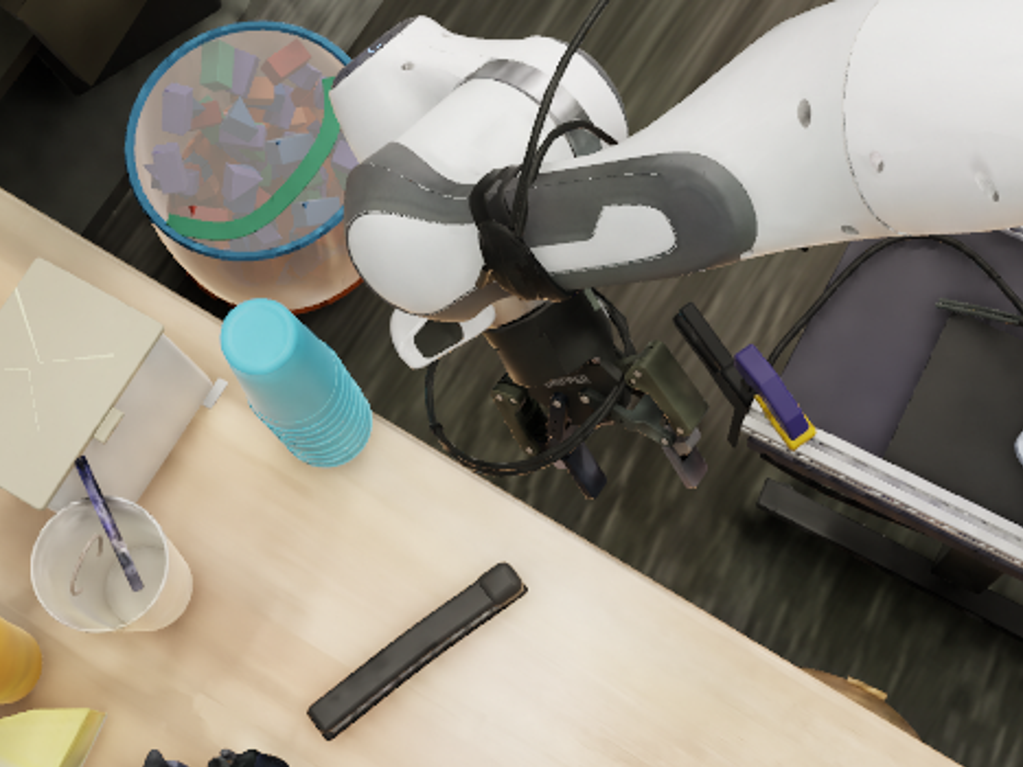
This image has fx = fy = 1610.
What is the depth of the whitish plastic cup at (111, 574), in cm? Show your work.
Actual size ≈ 12.6 cm
Endpoints: (49, 519), (167, 624)
Size in pixels = √((167 − 49)² + (624 − 519)²) = 158 px
Depth = focal length × actual size / size in pixels = 1610 × 12.6 / 158 = 128.4 cm
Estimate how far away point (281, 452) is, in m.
1.313
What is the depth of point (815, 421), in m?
1.352
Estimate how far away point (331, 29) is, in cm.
252.1
